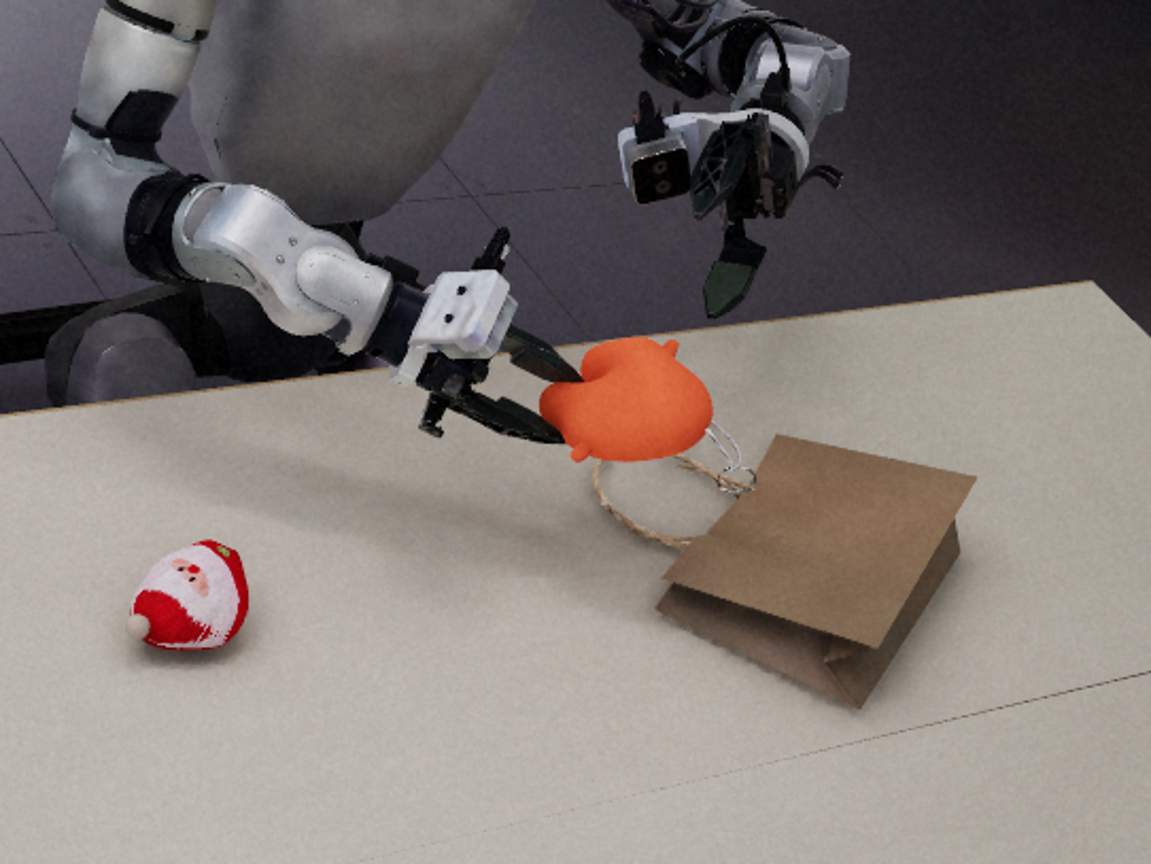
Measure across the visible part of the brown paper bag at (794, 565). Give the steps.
True span ≈ 21.2 cm
Endpoints: (629, 530), (934, 596)
Span in pixels = √((934 - 629)² + (596 - 530)²) = 312 px
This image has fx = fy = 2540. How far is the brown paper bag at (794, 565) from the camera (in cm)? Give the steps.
Distance = focal length · true span / span in pixels = 2540 · 21.2 / 312 = 172.6 cm
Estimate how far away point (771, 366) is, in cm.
187.6
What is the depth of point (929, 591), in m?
1.708
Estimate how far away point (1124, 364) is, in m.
2.016
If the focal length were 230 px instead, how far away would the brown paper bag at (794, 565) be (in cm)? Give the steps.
Distance = focal length · true span / span in pixels = 230 · 21.2 / 312 = 15.6 cm
